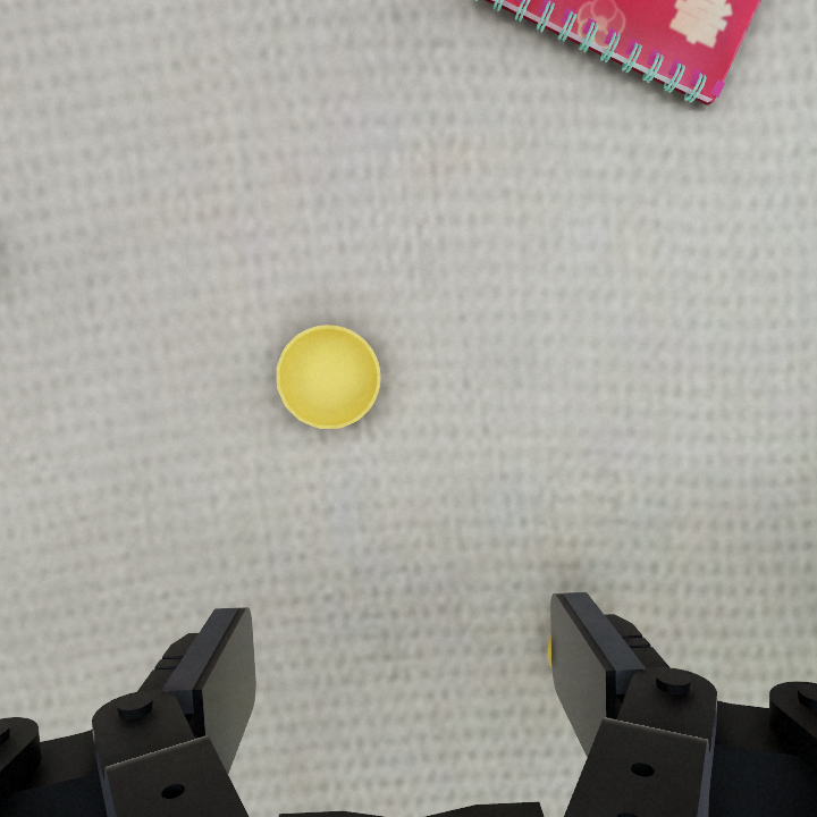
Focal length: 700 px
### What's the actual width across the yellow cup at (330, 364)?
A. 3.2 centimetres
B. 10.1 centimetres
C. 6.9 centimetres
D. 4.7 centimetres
D

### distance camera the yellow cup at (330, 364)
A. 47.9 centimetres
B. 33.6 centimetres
B

